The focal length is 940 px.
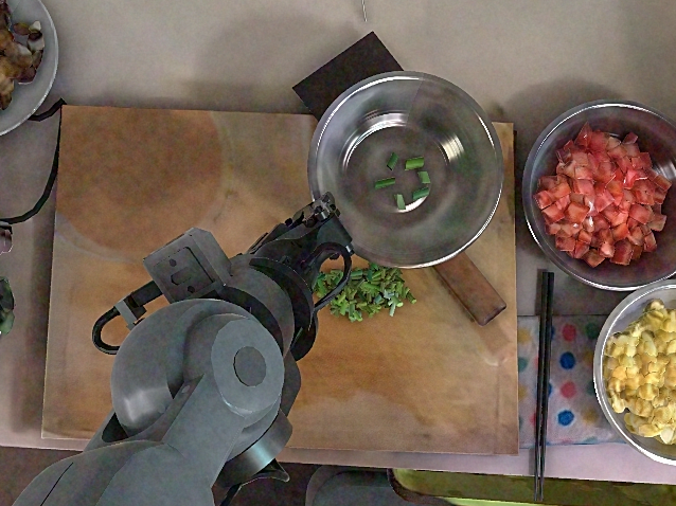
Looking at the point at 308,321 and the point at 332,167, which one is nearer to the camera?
the point at 308,321

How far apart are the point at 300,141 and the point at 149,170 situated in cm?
14.5

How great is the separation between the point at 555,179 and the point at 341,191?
224 mm

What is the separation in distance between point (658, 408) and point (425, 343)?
0.721 feet

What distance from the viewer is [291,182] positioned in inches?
35.17

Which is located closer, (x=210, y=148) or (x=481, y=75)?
(x=210, y=148)

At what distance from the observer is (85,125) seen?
0.885 m

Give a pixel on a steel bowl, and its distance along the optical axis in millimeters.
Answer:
[341, 136], 823 millimeters

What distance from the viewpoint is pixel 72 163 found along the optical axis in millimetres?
880

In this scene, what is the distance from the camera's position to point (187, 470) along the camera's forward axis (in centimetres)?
46.4

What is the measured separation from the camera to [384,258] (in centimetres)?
78.4

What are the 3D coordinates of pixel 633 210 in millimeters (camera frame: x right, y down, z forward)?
(286, -42, 912)

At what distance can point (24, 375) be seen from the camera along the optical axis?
88.4cm

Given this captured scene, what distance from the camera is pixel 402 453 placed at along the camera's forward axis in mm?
901

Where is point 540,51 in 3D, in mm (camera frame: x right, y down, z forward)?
(207, -206, 961)

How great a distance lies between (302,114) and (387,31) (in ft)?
0.439

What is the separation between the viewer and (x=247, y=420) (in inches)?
19.98

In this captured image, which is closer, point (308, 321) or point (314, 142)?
point (308, 321)
